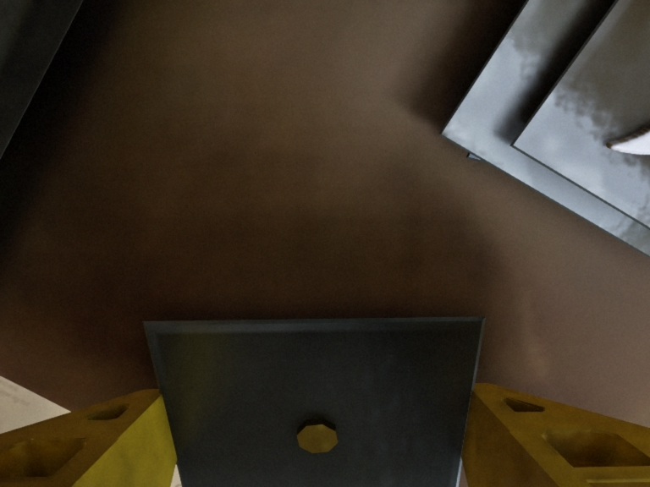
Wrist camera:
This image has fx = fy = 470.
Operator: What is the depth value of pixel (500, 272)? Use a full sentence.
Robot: Along the camera's viewing axis, pixel (500, 272) is 92 mm out.
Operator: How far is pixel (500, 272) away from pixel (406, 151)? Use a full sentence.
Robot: The distance separating pixel (500, 272) and pixel (406, 151) is roughly 31 mm.
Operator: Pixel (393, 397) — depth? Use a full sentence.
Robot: Seen from the camera, pixel (393, 397) lies at a depth of 87 mm.
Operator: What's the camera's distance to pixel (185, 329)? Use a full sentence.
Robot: From where the picture was taken, pixel (185, 329) is about 80 mm away.
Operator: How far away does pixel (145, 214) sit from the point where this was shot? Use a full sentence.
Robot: Pixel (145, 214) has a depth from the camera of 87 mm.
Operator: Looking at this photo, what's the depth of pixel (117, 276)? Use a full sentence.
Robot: From the viewpoint of this photo, pixel (117, 276) is 92 mm away.
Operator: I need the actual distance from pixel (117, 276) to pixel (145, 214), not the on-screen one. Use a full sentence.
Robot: The segment joining pixel (117, 276) and pixel (145, 214) has a length of 15 mm.
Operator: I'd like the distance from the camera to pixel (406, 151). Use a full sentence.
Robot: Along the camera's viewing axis, pixel (406, 151) is 82 mm out.
